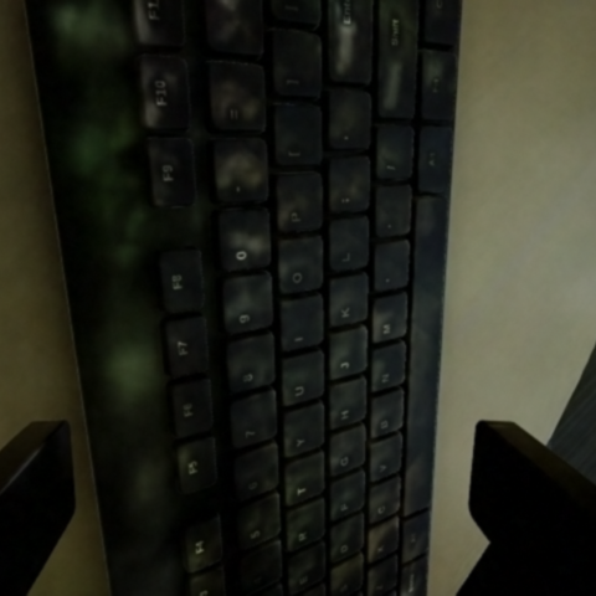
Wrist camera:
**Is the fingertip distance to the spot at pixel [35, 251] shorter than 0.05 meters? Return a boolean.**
False

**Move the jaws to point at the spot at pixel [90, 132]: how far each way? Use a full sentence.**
To point right at the spot at pixel [90, 132], I need to shift 0.043 meters left and 0.070 meters up.

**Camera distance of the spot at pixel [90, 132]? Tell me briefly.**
The depth of the spot at pixel [90, 132] is 0.106 meters.

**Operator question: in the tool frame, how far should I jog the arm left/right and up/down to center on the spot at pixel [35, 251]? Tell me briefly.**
Move the gripper 0.068 meters left and 0.040 meters up.

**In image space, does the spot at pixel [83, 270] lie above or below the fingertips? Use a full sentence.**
The spot at pixel [83, 270] appears above the fingertips in the shot.

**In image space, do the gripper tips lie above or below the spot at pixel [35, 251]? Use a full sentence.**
The gripper tips appear below the spot at pixel [35, 251] in the photo.

